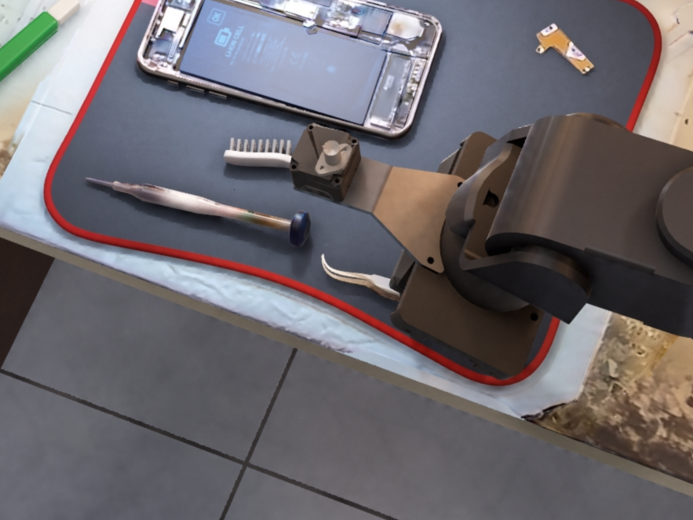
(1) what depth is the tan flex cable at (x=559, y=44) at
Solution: 101.4 centimetres
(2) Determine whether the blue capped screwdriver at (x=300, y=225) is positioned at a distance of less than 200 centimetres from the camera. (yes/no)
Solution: yes
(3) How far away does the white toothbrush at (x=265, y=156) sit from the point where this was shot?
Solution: 98.6 centimetres
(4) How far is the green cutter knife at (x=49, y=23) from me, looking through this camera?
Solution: 103.0 centimetres
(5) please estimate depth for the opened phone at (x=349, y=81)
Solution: 100.7 centimetres
